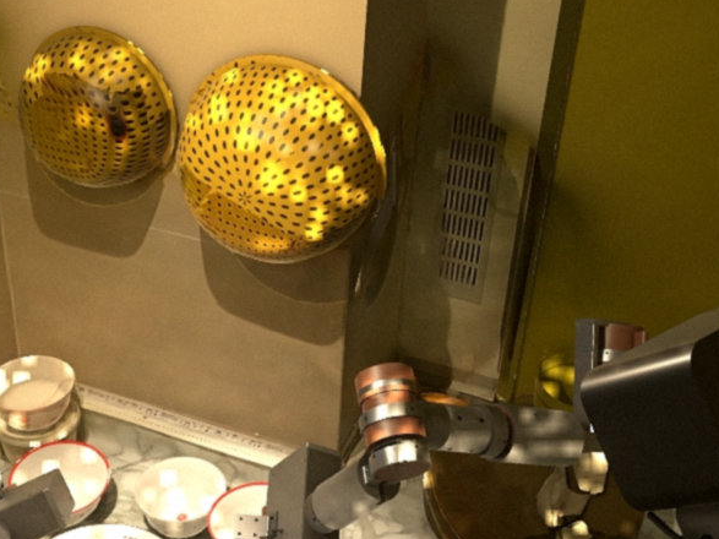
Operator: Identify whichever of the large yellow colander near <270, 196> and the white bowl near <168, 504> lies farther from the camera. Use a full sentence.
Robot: Comparing how far the large yellow colander near <270, 196> and the white bowl near <168, 504> are from the camera, the farther is the white bowl.
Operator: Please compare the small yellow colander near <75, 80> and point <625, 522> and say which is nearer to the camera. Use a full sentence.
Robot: Between the small yellow colander near <75, 80> and point <625, 522>, the one closer to the camera is the small yellow colander near <75, 80>.
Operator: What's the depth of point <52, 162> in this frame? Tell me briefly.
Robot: Looking through the camera, point <52, 162> is about 1.15 meters away.
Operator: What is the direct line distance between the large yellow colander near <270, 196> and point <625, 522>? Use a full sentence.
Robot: The segment joining the large yellow colander near <270, 196> and point <625, 522> has a length of 0.61 meters.
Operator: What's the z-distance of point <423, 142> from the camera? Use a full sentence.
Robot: By my estimate, point <423, 142> is 1.35 meters from the camera.
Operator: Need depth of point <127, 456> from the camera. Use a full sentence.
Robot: Relative to the camera, point <127, 456> sits at a depth of 1.42 meters.
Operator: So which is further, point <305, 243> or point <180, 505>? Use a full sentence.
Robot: Measured from the camera, the farther of point <305, 243> and point <180, 505> is point <180, 505>.
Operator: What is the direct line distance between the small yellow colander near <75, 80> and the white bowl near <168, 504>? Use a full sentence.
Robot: A straight line from the small yellow colander near <75, 80> to the white bowl near <168, 504> would be 0.55 meters long.
